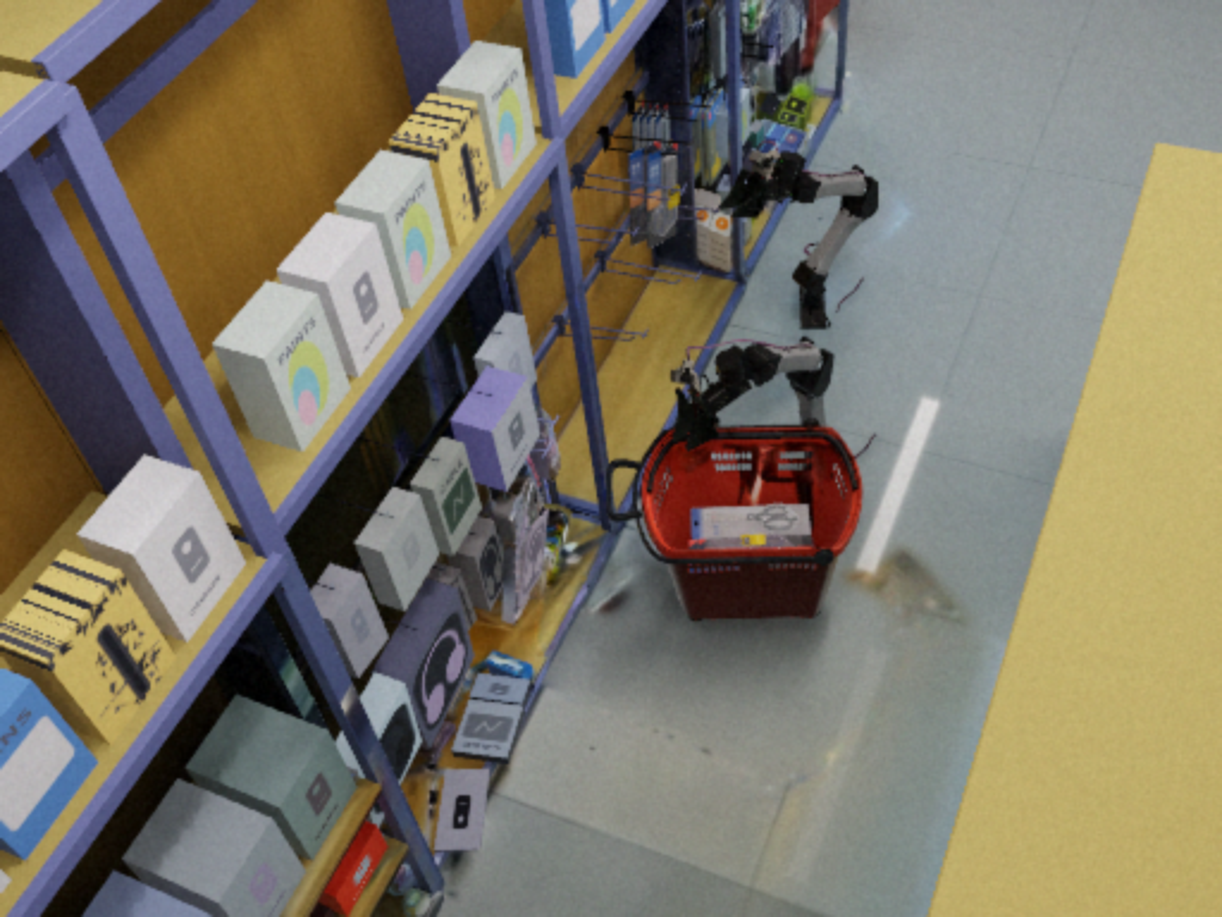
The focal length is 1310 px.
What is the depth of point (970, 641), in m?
3.093
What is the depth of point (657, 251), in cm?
396.9
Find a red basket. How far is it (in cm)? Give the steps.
Position in the image: (731, 595)
Edges: (733, 425), (737, 618)
Size in the image = √((737 − 733)² + (618 − 425)²) = 193 px
Real size ≈ 46.1 cm
Distance from the camera = focal length × real size ÷ size in the image = 1310 × 46.1 ÷ 193 = 312.9 cm
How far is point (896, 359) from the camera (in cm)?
371.0
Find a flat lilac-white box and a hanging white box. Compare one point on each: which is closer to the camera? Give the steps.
Flat lilac-white box: pixel (457, 813), depth ≈ 285.3 cm
Hanging white box: pixel (387, 552), depth ≈ 240.1 cm
Depths: 240.1 < 285.3
Answer: hanging white box
